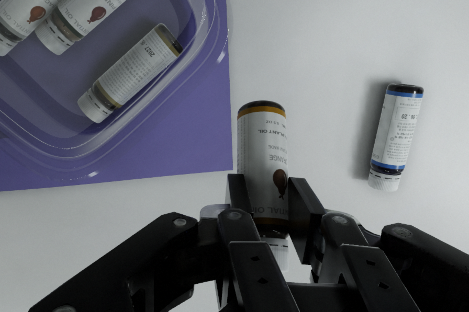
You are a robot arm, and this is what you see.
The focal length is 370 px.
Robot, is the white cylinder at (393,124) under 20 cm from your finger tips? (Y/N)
Y
